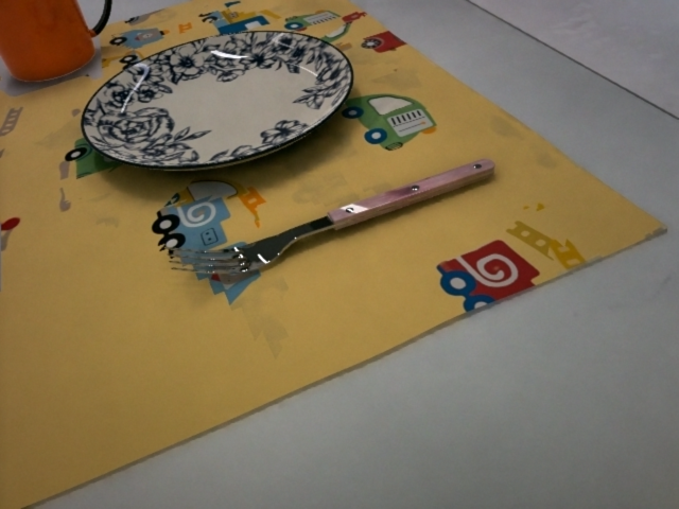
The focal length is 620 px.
Query: The point at (393, 177) — depth? In centimetres, please. Leave out the unit.
Result: 42.0
Query: Give me the range from the camera to the pink handled utensil @ (344, 215). In centimetres, please. Leave out the unit.
Result: 37.9
Query: What depth would a depth sensor at the camera report for the point at (405, 187)? In centimetres, please. Leave out the unit.
Result: 39.5
Query: Work out how far the point at (419, 478) is from the camera's viewpoint. In centimetres, please. Leave out the unit.
Result: 26.2
